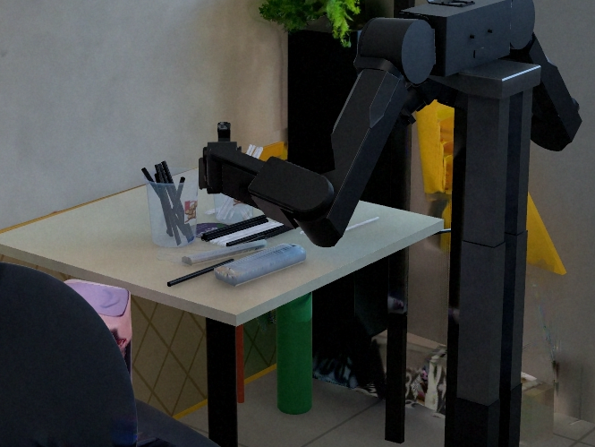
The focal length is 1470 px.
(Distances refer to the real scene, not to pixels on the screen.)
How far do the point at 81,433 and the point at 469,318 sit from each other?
2.664ft

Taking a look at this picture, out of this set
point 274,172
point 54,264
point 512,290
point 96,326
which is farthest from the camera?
point 54,264

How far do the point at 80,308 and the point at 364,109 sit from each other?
675 mm

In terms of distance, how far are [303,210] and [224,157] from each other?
9.82 inches

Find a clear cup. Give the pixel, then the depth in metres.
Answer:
[182,201], 3.423 metres

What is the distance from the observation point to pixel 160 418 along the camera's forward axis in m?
3.25

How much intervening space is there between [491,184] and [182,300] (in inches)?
28.59

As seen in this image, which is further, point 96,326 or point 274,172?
point 96,326

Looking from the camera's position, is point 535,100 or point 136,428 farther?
point 535,100

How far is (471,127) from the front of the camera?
9.448 ft

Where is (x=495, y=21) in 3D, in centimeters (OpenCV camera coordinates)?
(39.6, -40.5, 293.3)

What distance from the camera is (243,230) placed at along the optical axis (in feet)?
11.70

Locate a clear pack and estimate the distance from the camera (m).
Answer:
[205,253], 3.371 m

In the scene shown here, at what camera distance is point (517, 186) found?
2.96 metres

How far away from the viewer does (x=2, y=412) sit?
3024 millimetres

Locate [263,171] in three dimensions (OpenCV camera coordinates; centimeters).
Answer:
(-6.2, -9.4, 266.8)

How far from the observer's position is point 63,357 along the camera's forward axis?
2870mm

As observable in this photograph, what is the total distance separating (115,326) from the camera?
120.25 inches

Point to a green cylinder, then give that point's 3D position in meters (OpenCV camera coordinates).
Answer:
(296, 393), at (-0.003, 0.499, 4.315)

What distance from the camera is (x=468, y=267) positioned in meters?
2.97
